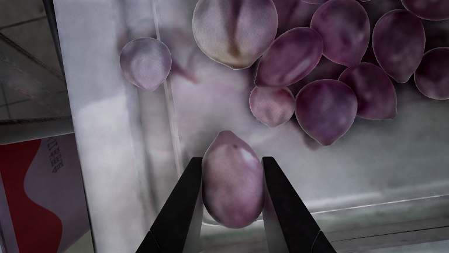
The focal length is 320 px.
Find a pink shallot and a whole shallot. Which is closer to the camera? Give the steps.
Pink shallot: at (223, 174), depth ≈ 10.3 cm
Whole shallot: at (383, 95), depth ≈ 13.4 cm
Comparison: 10.3 < 13.4
Closer to the camera: pink shallot
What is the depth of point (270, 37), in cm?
12.6
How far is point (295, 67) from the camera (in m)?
0.13
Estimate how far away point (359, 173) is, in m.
0.15
